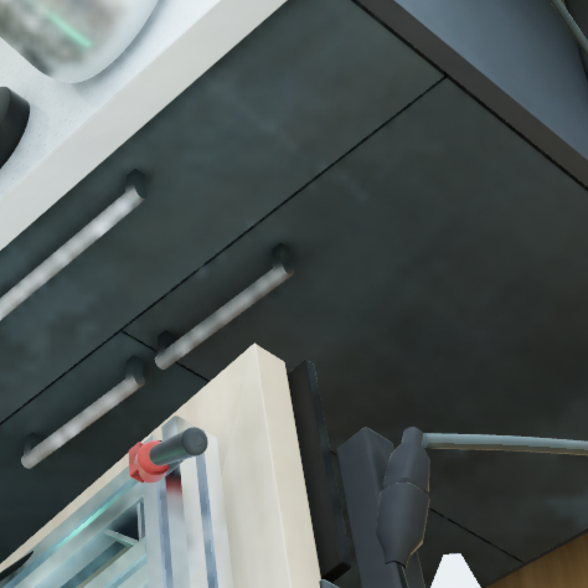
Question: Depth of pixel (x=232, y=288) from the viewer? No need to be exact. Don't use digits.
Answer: five feet

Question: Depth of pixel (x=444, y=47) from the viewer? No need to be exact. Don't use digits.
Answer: four feet

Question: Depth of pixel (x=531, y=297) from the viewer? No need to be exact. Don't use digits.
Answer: five feet

